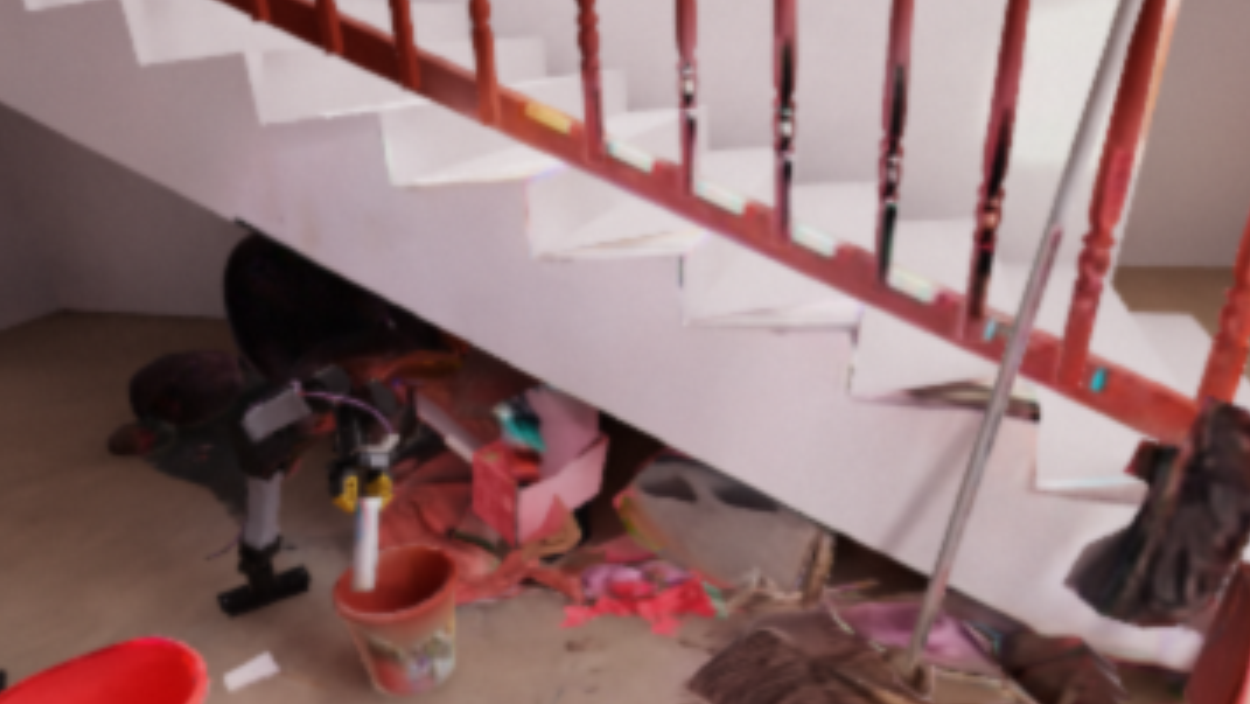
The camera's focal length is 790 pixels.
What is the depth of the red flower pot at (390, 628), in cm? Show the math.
Physical size ~ 28.2 cm
Opposite edges: (395, 546), (395, 696)
Apparent size = 696 - 546 = 150 px
Distance = focal length * physical size / apparent size = 790 * 28.2 / 150 = 148.5 cm
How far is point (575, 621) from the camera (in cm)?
162.0
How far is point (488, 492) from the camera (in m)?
1.696
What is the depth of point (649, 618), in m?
1.601
